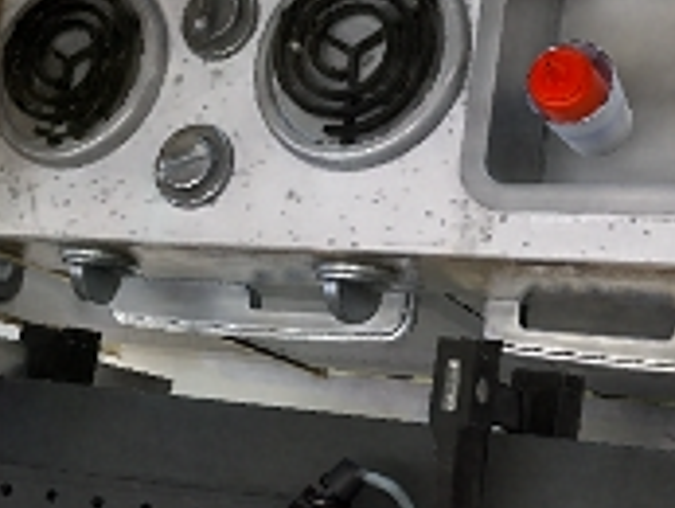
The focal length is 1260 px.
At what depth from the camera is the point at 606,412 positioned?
46.47 inches

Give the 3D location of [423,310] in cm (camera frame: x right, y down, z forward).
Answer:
(6.1, 4.0, 87.6)

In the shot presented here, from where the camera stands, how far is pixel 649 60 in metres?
0.724

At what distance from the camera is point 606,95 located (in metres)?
0.674

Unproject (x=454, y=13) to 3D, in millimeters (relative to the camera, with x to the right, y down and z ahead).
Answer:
(65, -133, 699)

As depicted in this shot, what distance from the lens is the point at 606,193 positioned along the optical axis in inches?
25.32

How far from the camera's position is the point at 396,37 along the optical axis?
2.317 ft

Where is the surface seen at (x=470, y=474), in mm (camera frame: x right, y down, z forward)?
(49, 82, 461)

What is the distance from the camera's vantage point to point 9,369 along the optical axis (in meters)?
0.625

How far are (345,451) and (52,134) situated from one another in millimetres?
369

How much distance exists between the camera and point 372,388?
129.2 cm

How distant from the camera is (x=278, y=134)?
2.395ft

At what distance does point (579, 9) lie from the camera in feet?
2.467
